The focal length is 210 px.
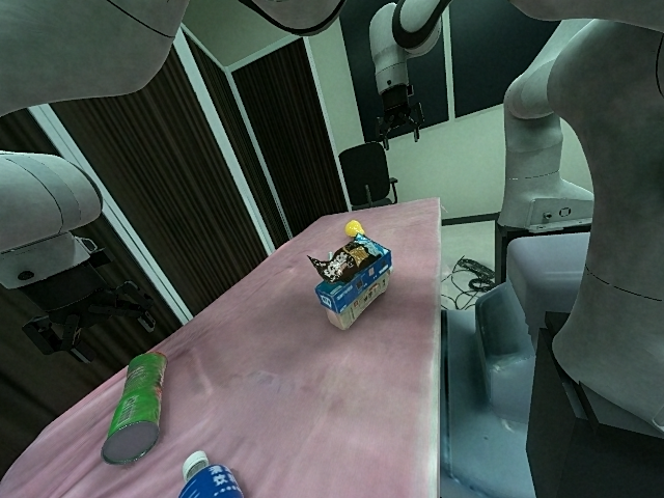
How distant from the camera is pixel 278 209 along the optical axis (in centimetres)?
163.1

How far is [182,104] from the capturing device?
0.848 meters

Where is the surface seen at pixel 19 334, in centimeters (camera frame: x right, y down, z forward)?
(-63.8, 17.5, 43.8)

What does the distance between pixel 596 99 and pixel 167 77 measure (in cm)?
117.3

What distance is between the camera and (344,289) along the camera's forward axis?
435mm

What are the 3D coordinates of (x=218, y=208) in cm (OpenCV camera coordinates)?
(-49.9, -18.0, 94.2)

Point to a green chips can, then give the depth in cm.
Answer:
[144, 372], 44.0 cm

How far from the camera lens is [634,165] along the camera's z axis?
0.183 metres

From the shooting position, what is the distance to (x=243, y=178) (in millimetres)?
1074

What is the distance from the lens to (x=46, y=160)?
25.6cm

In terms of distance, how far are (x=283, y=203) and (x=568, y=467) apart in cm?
163.8

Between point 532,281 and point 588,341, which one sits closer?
point 588,341

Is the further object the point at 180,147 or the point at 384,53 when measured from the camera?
the point at 180,147

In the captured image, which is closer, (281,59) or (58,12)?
(58,12)

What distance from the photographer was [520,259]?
492 millimetres

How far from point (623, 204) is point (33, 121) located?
1.025m

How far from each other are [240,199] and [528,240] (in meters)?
1.108

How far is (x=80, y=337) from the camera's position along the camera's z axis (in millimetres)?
513
